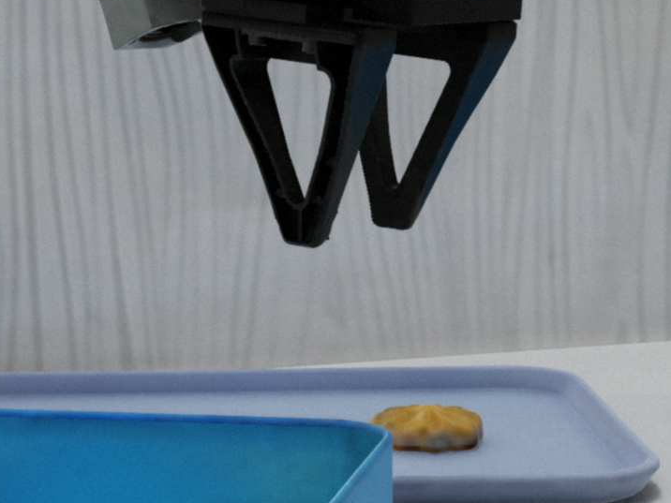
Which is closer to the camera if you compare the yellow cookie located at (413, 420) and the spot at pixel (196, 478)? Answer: Should be the spot at pixel (196, 478).
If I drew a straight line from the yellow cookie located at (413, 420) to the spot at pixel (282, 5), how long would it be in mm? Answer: My estimate is 224 mm.
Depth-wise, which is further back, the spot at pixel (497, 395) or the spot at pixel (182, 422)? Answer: That's the spot at pixel (497, 395).
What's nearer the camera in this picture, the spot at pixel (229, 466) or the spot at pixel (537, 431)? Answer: Pretty sure it's the spot at pixel (229, 466).
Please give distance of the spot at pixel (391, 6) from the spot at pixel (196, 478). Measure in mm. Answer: About 154 mm apart.
